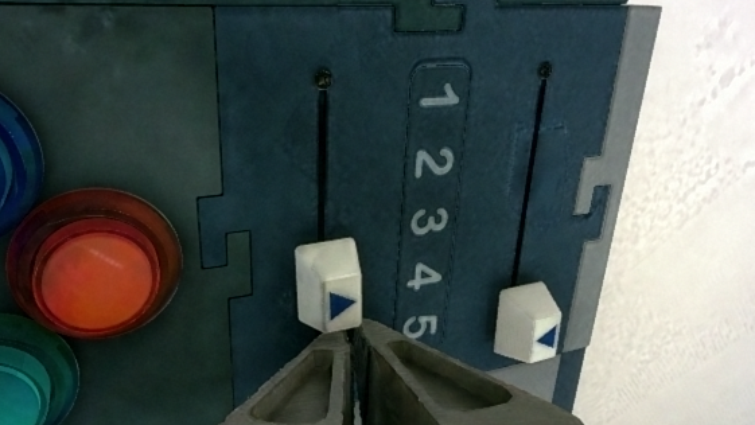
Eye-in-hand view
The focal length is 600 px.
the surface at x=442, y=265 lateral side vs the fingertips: right
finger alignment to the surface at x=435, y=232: right by 2.2 cm, then up by 2.6 cm
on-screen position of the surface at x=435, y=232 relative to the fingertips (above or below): above
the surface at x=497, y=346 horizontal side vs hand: right
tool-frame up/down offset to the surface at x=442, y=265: up by 1.7 cm
